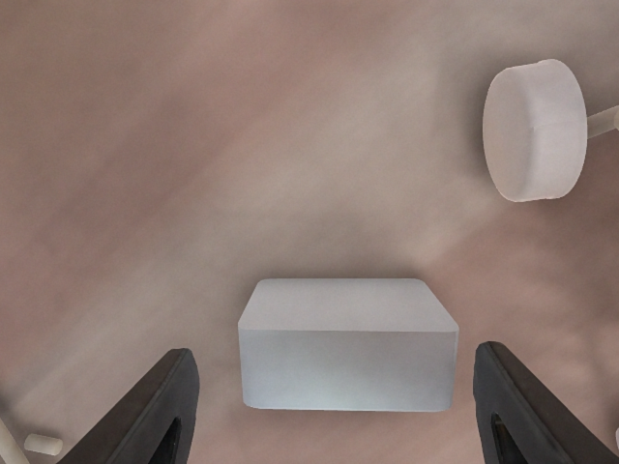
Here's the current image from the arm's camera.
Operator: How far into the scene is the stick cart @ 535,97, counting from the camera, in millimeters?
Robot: approximately 81mm
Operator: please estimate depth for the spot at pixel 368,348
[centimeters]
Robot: approximately 9.5cm
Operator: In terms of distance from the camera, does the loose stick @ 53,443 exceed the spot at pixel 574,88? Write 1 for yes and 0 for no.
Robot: 1
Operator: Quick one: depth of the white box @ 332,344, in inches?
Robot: approximately 3.7in
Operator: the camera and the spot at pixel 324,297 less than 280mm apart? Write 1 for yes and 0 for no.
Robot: 1
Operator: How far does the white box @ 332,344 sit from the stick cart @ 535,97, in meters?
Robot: approximately 0.068m
